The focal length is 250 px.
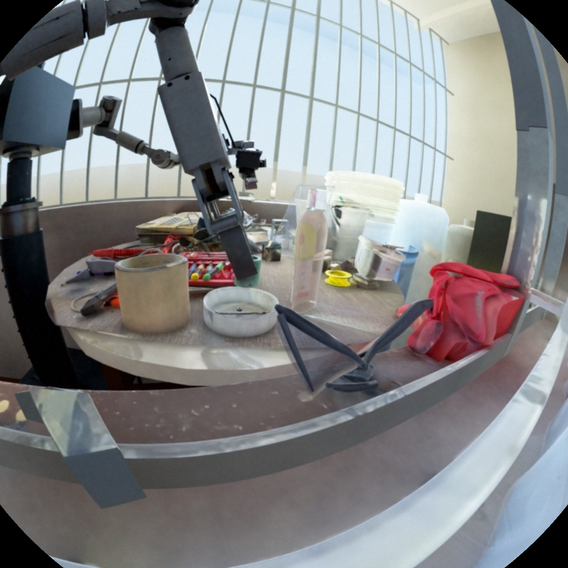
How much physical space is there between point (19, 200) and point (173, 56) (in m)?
0.615

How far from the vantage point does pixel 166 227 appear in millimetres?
660

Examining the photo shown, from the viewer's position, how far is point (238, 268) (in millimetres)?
252

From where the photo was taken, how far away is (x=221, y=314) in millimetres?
302

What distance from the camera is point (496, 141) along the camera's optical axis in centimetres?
106.8

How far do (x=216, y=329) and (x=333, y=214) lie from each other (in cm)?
46.4

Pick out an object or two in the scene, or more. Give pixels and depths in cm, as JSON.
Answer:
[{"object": "beige hollow cylinder", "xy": [155, 293], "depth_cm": 23.4}, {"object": "white plastic tub", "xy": [385, 258], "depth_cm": 43.8}, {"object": "small dark block", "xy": [273, 254], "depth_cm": 59.4}, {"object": "red cloth", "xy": [448, 322], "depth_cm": 20.8}, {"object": "clear bottle", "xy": [316, 226], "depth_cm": 30.5}]

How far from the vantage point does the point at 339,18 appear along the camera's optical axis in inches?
32.42

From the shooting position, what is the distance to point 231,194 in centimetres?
20.5

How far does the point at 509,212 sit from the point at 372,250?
1535mm

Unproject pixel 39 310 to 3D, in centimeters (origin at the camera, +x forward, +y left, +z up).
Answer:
(45.5, 69.4, -7.6)

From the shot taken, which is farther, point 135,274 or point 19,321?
point 19,321

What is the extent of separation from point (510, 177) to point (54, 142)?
7.462 ft

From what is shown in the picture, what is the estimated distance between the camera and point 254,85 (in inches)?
34.58

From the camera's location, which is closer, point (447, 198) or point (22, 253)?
point (22, 253)

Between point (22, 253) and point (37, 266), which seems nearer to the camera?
point (22, 253)

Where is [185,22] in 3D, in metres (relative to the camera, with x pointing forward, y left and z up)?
(0.157, 0.117, 0.310)

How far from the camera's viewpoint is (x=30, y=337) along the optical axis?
17.19 inches
